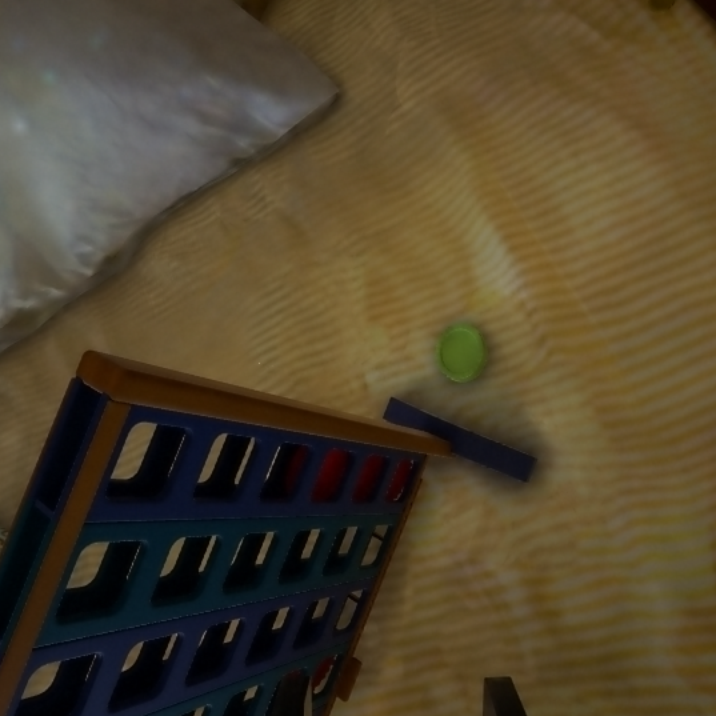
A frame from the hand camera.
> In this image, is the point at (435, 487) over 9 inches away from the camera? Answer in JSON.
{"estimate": true}
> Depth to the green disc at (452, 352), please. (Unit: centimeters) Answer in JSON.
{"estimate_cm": 35.9}
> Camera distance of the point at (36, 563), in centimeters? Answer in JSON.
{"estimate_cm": 15.6}
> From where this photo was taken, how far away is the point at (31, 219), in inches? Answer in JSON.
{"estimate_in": 19.1}
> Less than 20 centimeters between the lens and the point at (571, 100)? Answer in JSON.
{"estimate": false}
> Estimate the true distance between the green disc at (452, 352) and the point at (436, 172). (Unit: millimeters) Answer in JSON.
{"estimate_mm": 114}
